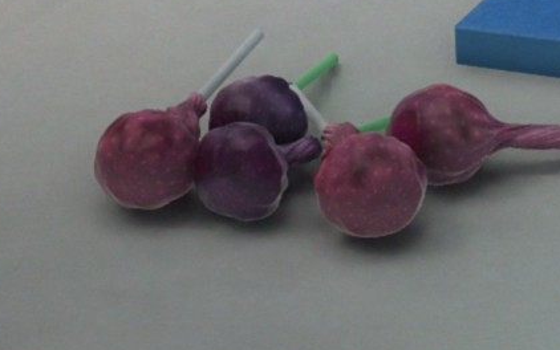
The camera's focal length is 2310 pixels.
Distance of the purple lollipop seen at [223, 170] from the lens?
=> Around 569 mm.
Is it more than 350 mm from the camera to the pink lollipop seen at [146, 165]?
=> Yes.
dist point [41, 255] to the purple lollipop seen at [223, 170]?
=> Around 50 mm.
how far between the pink lollipop seen at [146, 165] and point [543, 166]
=> Around 103 mm.
In the actual world, point [19, 285] is how far from point [556, 207]?
=> Around 134 mm.
Quick check: how far is point [339, 25] from point [478, 296]?
=> Around 169 mm.
Can you tell how far point [41, 255] is from the camera?
=> Around 574 mm.
